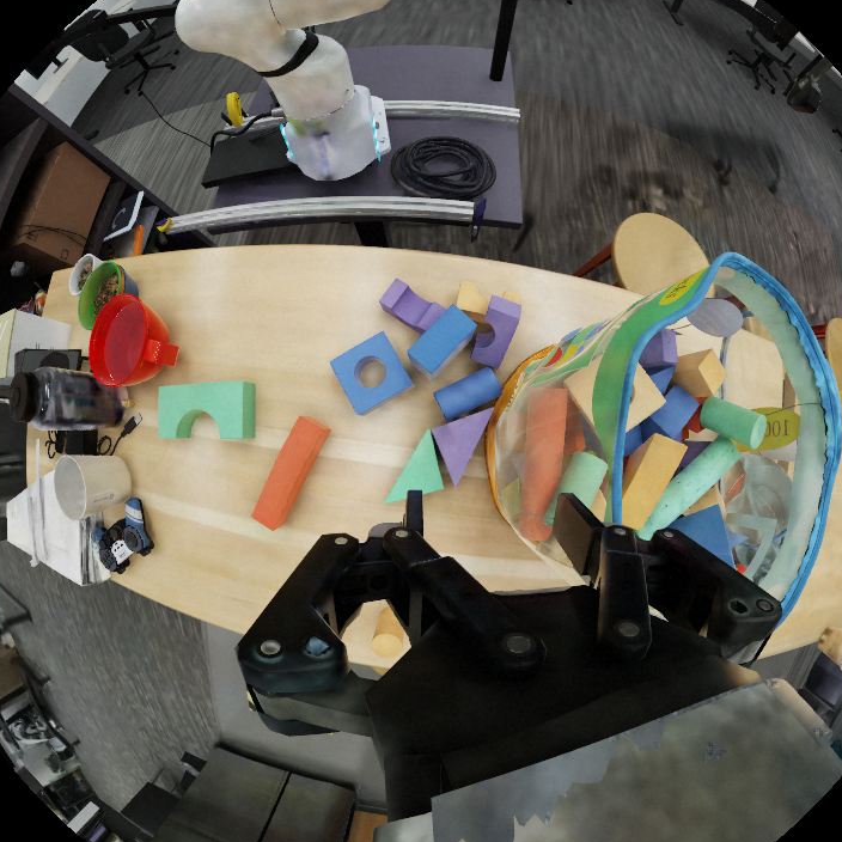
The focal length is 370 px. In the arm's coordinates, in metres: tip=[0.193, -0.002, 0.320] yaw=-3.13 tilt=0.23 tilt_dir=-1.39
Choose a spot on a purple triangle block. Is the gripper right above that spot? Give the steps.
Purple triangle block: at (463, 445)
Spot straight below the gripper: (455, 456)
Offset right in the image ≈ 0.009 m
Offset up in the image ≈ 0.014 m
Image right, in the arm's axes = (cos(yaw), sin(yaw)) = (cos(-3.13), sin(-3.13)) = (-1.000, -0.012)
Image up, in the arm's axes = (-sin(yaw), cos(yaw)) = (0.012, -1.000)
Move = offset right * image right + offset up * image up = 0.009 * (-1.000, -0.012) + 0.014 * (0.012, -1.000) = (-0.009, -0.014) m
Goal = tip + move = (0.193, -0.002) + (-0.009, -0.014) = (0.184, -0.016) m
Distance to move = sqrt((-0.009)^2 + (-0.014)^2) = 0.017 m
Lined up (within 0.02 m)? 0.017 < 0.02, so yes
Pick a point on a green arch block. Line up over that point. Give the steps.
Green arch block: at (237, 398)
Spot straight below the gripper: (455, 456)
Offset right in the image ≈ -0.278 m
Offset up in the image ≈ 0.063 m
Image right, in the arm's axes = (cos(yaw), sin(yaw)) = (cos(-3.13), sin(-3.13)) = (-1.000, -0.012)
Image up, in the arm's axes = (-sin(yaw), cos(yaw)) = (0.012, -1.000)
Move = offset right * image right + offset up * image up = -0.278 * (-1.000, -0.012) + 0.063 * (0.012, -1.000) = (0.279, -0.060) m
Goal = tip + move = (0.193, -0.002) + (0.279, -0.060) = (0.472, -0.062) m
Distance to move = sqrt(0.279^2 + (-0.060)^2) = 0.285 m
Lined up already (within 0.02 m)? 0.285 >= 0.02, so no
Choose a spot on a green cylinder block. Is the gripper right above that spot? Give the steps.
Green cylinder block: at (711, 418)
Spot straight below the gripper: (455, 456)
Offset right in the image ≈ 0.278 m
Offset up in the image ≈ 0.053 m
Image right, in the arm's axes = (cos(yaw), sin(yaw)) = (cos(-3.13), sin(-3.13)) = (-1.000, -0.012)
Image up, in the arm's axes = (-sin(yaw), cos(yaw)) = (0.012, -1.000)
Move = offset right * image right + offset up * image up = 0.278 * (-1.000, -0.012) + 0.053 * (0.012, -1.000) = (-0.277, -0.056) m
Goal = tip + move = (0.193, -0.002) + (-0.277, -0.056) = (-0.084, -0.058) m
Distance to move = sqrt((-0.277)^2 + (-0.056)^2) = 0.283 m
Lined up (within 0.02 m)? 0.283 >= 0.02, so no
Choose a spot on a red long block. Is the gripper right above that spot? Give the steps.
Red long block: at (282, 487)
Spot straight below the gripper: (455, 456)
Offset right in the image ≈ -0.211 m
Offset up in the image ≈ -0.047 m
Image right, in the arm's axes = (cos(yaw), sin(yaw)) = (cos(-3.13), sin(-3.13)) = (-1.000, -0.012)
Image up, in the arm's axes = (-sin(yaw), cos(yaw)) = (0.012, -1.000)
Move = offset right * image right + offset up * image up = -0.211 * (-1.000, -0.012) + (-0.047) * (0.012, -1.000) = (0.210, 0.050) m
Goal = tip + move = (0.193, -0.002) + (0.210, 0.050) = (0.403, 0.048) m
Distance to move = sqrt(0.210^2 + 0.050^2) = 0.216 m
Lined up (within 0.02 m)? 0.216 >= 0.02, so no
